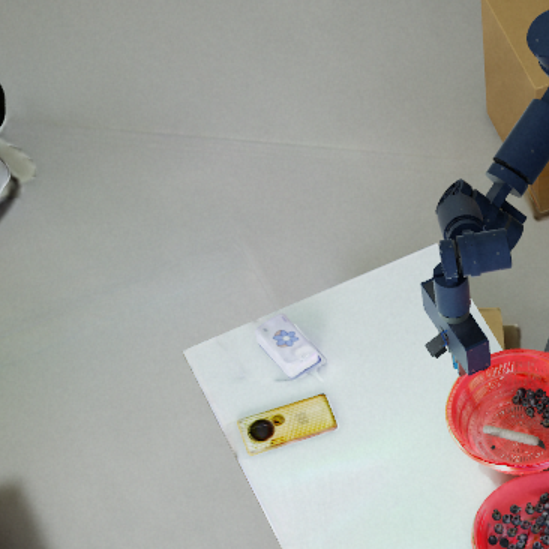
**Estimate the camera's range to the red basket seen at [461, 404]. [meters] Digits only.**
4.57

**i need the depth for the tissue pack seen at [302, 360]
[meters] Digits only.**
4.67

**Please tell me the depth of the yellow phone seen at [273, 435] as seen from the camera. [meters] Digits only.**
4.62

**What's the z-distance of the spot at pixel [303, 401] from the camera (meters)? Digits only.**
4.66

